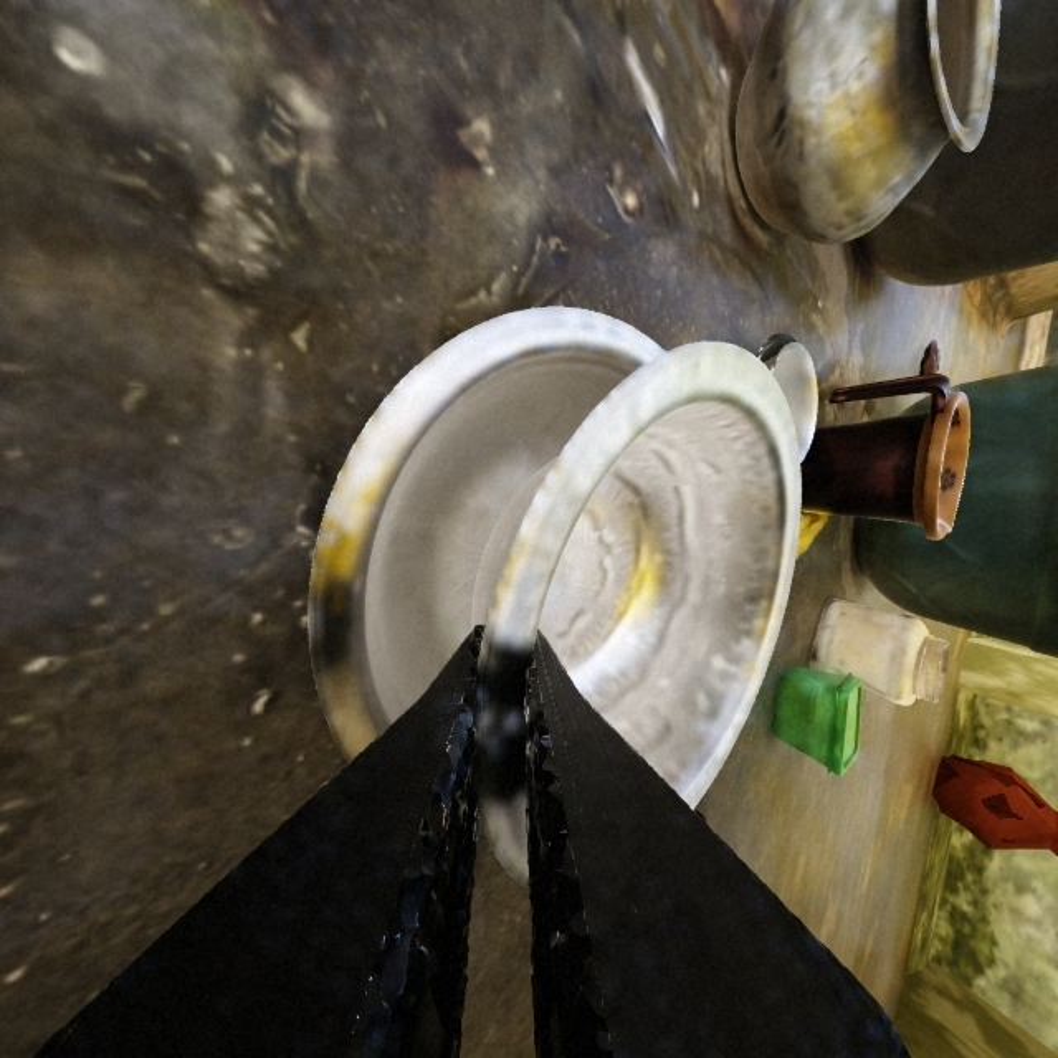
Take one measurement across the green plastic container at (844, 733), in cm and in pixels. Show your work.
Physical span ≈ 12.3 cm
Edge pixels: (841, 775), (851, 672)
Apparent span = √((851 − 841)² + (775 − 672)²) = 103 px
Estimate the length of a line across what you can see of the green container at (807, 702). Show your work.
Physical span ≈ 10.5 cm
Edge pixels: (798, 750), (814, 669)
Apparent span = √((814 − 798)² + (750 − 669)²) = 83 px
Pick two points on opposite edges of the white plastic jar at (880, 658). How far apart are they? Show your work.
Physical span ≈ 11.6 cm
Edge pixels: (870, 692), (894, 611)
Apparent span = √((894 − 870)² + (692 − 611)²) = 84 px
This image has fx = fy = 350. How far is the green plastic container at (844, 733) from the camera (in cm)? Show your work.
Distance from the camera = focal length × physical span ÷ apparent span = 350 × 12.3 ÷ 103 = 41.8 cm
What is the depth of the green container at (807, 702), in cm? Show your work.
Distance from the camera = focal length × physical span ÷ apparent span = 350 × 10.5 ÷ 83 = 44.3 cm
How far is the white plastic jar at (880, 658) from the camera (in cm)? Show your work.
Distance from the camera = focal length × physical span ÷ apparent span = 350 × 11.6 ÷ 84 = 48.3 cm
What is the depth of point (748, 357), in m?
0.106
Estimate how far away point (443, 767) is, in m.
0.044
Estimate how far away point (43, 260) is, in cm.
10.8
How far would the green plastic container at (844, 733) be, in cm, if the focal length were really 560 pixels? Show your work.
Distance from the camera = focal length × physical span ÷ apparent span = 560 × 12.3 ÷ 103 = 66.9 cm
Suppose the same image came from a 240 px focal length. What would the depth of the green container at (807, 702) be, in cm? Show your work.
Distance from the camera = focal length × physical span ÷ apparent span = 240 × 10.5 ÷ 83 = 30.4 cm
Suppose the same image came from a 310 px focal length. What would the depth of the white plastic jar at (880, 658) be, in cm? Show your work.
Distance from the camera = focal length × physical span ÷ apparent span = 310 × 11.6 ÷ 84 = 42.8 cm
